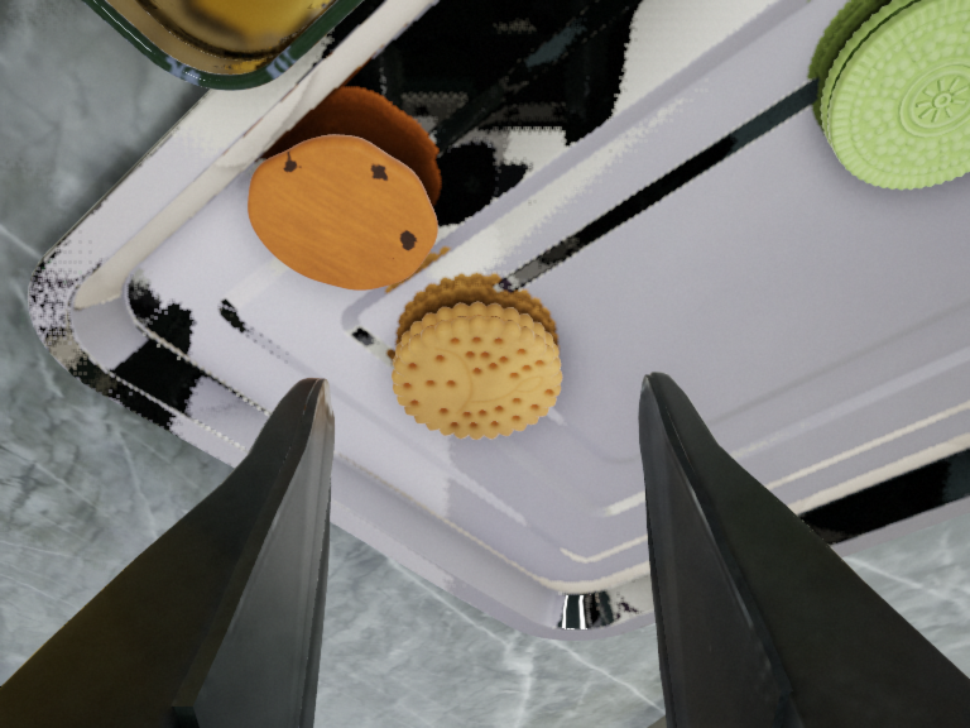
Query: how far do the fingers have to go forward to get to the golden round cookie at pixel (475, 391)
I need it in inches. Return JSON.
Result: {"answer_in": 2.4}
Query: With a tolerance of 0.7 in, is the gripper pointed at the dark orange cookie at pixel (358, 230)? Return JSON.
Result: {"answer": false}
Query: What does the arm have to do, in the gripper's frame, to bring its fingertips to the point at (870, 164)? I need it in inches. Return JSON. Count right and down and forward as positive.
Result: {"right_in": 3.3, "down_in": -1.7, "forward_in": 1.8}
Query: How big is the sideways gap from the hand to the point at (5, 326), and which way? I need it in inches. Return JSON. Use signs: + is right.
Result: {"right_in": -5.4}
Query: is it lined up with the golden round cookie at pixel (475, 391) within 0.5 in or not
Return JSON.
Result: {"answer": false}
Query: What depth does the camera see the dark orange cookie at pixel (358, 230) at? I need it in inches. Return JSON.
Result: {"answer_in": 7.4}
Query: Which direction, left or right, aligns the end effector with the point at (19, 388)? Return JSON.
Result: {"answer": "left"}
